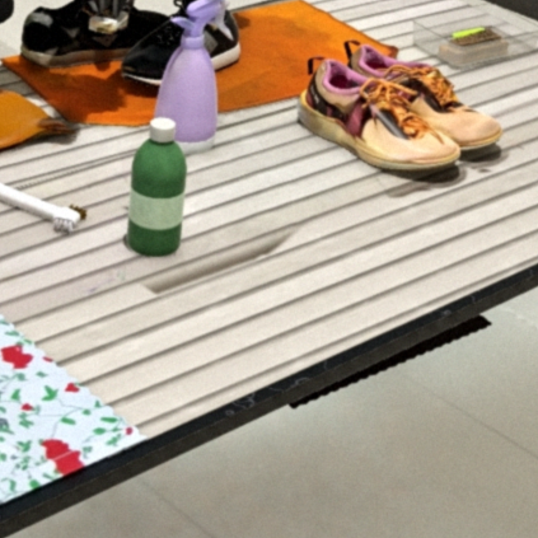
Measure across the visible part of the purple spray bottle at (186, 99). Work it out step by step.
True size ≈ 8.0 cm
Edge pixels: (156, 99), (217, 99)
Size in the image = 217 - 156 = 61 px
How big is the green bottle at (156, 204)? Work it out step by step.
True size ≈ 16.5 cm
Edge pixels: (153, 256), (162, 118)
Size in the image = √((162 - 153)² + (256 - 118)²) = 138 px
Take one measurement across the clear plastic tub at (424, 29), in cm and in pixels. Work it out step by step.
True size ≈ 19.7 cm
Edge pixels: (416, 48), (535, 24)
Size in the image = √((535 - 416)² + (48 - 24)²) = 121 px
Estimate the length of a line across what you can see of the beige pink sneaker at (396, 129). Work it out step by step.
True size ≈ 24.2 cm
Edge pixels: (301, 93), (460, 154)
Size in the image = √((460 - 301)² + (154 - 93)²) = 170 px
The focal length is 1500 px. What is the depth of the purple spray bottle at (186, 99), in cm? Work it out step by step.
Depth = focal length · true size / size in the image = 1500 · 8.0 / 61 = 196.7 cm
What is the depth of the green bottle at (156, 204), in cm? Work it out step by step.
Depth = focal length · true size / size in the image = 1500 · 16.5 / 138 = 179.3 cm
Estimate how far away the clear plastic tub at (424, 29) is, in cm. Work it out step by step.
Depth = focal length · true size / size in the image = 1500 · 19.7 / 121 = 244.2 cm
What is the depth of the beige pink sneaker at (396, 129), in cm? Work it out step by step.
Depth = focal length · true size / size in the image = 1500 · 24.2 / 170 = 213.5 cm
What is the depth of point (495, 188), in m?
1.95
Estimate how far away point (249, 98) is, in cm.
214.7
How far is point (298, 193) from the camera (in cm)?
190.5
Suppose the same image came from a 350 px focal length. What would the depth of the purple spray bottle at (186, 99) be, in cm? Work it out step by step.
Depth = focal length · true size / size in the image = 350 · 8.0 / 61 = 45.9 cm
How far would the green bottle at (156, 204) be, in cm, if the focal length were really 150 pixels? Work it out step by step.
Depth = focal length · true size / size in the image = 150 · 16.5 / 138 = 17.9 cm
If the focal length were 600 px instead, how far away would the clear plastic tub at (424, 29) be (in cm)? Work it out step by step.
Depth = focal length · true size / size in the image = 600 · 19.7 / 121 = 97.7 cm
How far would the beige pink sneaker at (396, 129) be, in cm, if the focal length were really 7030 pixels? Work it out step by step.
Depth = focal length · true size / size in the image = 7030 · 24.2 / 170 = 1000.7 cm
